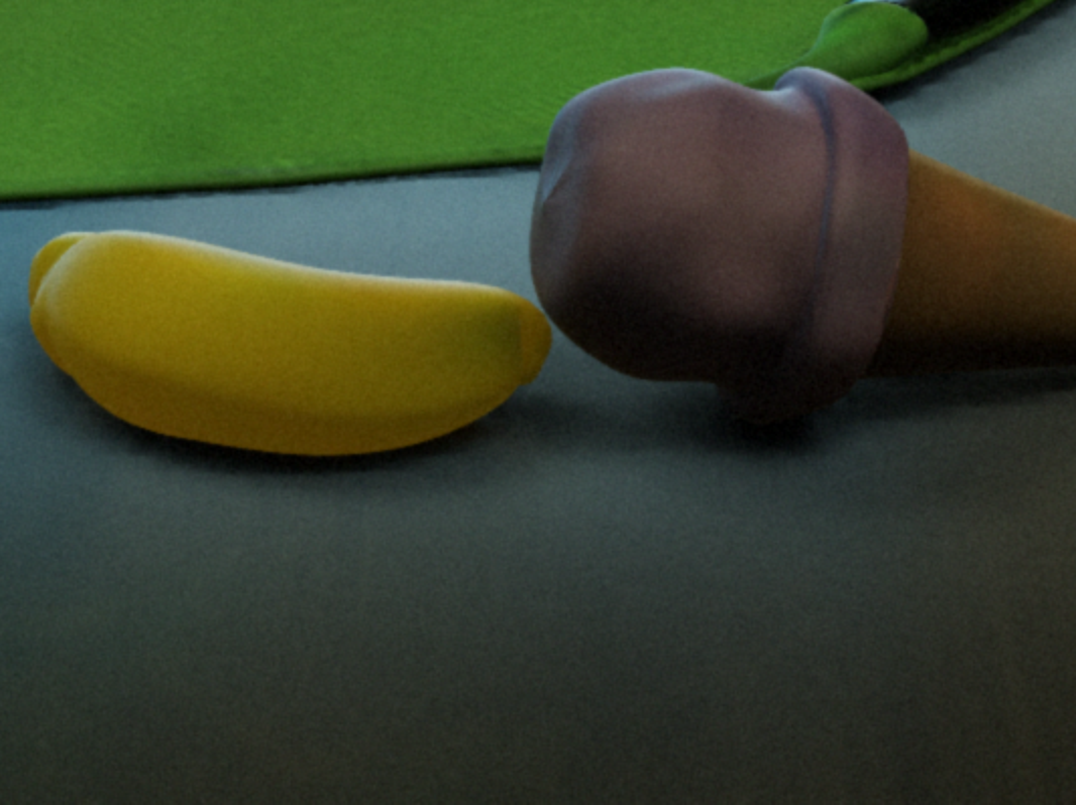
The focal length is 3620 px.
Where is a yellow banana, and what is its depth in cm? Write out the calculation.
Position in the image: (188, 354)
Opposite edges: (30, 314), (514, 389)
Size in pixels = sqrt((514 - 30)^2 + (389 - 314)^2) = 490 px
Real size: about 5.9 cm
Distance = focal length * real size / size in pixels = 3620 * 5.9 / 490 = 43.6 cm
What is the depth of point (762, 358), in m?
0.406
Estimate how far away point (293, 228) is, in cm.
47.6
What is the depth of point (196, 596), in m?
0.388
